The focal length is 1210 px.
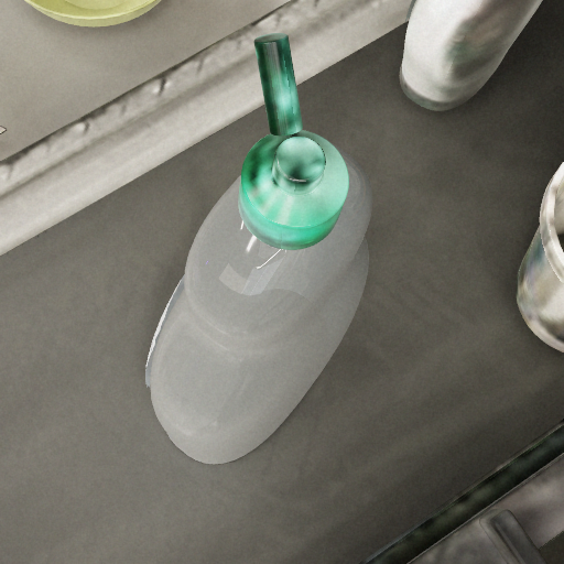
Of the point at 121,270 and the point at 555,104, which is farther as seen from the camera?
the point at 555,104

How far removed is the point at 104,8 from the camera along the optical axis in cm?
67.9

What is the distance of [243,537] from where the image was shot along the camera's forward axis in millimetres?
480

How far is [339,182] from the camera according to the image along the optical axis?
0.287 m

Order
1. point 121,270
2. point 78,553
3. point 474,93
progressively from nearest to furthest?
point 78,553 < point 121,270 < point 474,93

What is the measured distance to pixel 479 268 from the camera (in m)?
0.522

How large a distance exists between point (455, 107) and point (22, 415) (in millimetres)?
233

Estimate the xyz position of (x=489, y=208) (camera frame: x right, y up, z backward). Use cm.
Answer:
(9.1, 3.2, -53.0)

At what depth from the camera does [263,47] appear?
0.894 feet

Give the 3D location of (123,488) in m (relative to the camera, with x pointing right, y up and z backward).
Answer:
(-0.063, -0.083, -0.482)

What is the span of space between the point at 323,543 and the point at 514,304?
0.432 ft

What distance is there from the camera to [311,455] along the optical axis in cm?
49.2

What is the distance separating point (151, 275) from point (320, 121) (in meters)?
0.103

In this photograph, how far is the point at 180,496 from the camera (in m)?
0.483

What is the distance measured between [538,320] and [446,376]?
1.75 inches

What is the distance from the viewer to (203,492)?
19.04 inches

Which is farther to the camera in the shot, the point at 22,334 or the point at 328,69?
the point at 328,69
